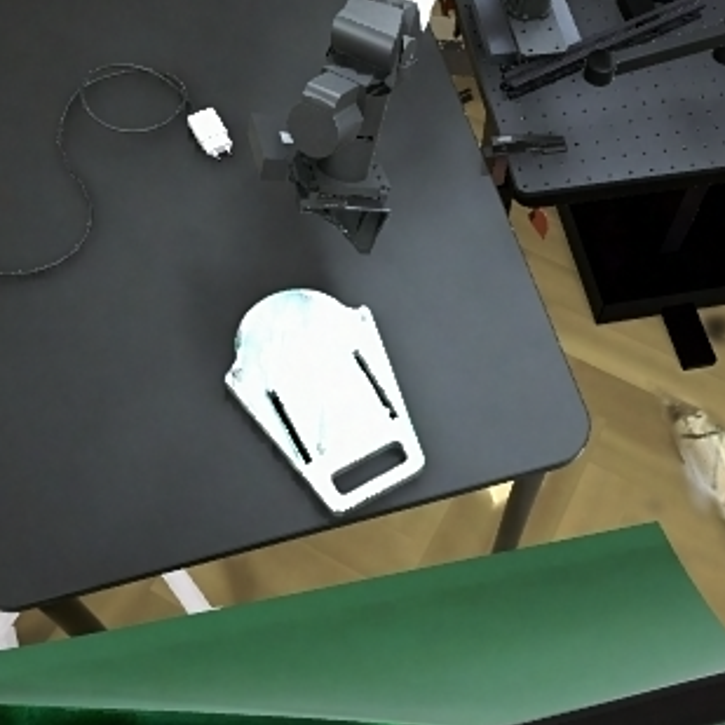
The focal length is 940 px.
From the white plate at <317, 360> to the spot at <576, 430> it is 31.1 centimeters.
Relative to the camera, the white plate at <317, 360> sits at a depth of 112.1 centimeters.
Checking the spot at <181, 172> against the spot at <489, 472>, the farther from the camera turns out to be the spot at <181, 172>.
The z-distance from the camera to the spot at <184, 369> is 114.2 centimeters.
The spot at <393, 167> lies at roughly 128.0 centimeters from the camera.
